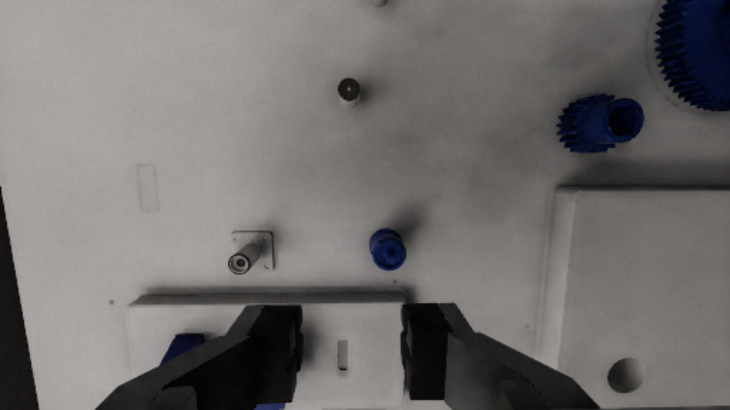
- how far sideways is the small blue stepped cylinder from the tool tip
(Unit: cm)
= 1.4 right
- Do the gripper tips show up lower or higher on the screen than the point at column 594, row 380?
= Higher
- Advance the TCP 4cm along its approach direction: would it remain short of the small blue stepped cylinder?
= No
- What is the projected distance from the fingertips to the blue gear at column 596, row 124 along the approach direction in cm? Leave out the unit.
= 3.1
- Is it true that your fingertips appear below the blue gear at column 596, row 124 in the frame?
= Yes
